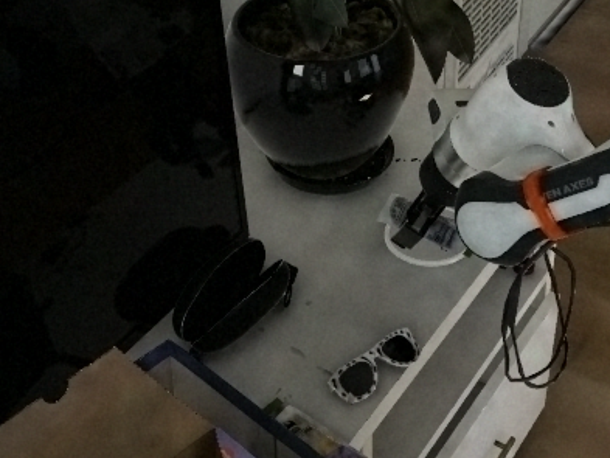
<question>Which lies at a shorter distance from the camera: point (79, 69) or the dark plant pot at pixel (320, 106)?</question>
<answer>Point (79, 69).</answer>
<question>I need to know: is the open black glasses case at pixel (202, 315) nearer the camera than point (565, 305) is?</question>
<answer>Yes.</answer>
<question>If you stretched a string from point (45, 392) straight to the open black glasses case at pixel (202, 315), how long would it be?</question>
<answer>About 0.2 meters.</answer>
<question>Work out how far point (607, 289) is from the dark plant pot at pixel (320, 106).</question>
<answer>About 1.0 meters.</answer>
<question>How far is point (607, 289) from where the picture was taken?</question>
<answer>About 2.1 meters.</answer>
<question>How much extra distance from the camera does point (523, 33) have compared with point (45, 392)?</question>
<answer>About 1.7 meters.</answer>
